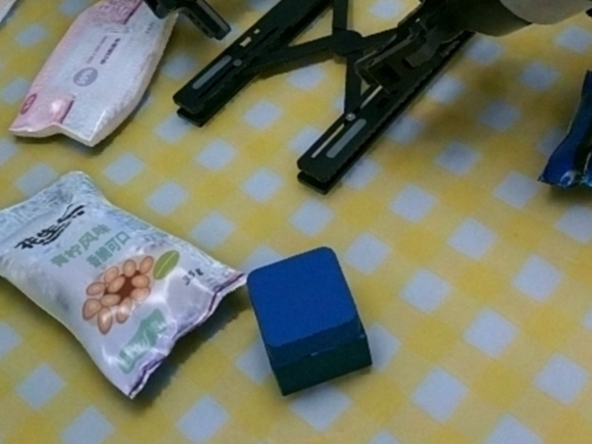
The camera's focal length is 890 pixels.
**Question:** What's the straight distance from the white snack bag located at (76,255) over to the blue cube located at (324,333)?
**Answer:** The distance is about 196 mm.

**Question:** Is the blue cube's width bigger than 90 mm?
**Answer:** No.

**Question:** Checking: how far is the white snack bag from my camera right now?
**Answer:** It's about 625 mm away.

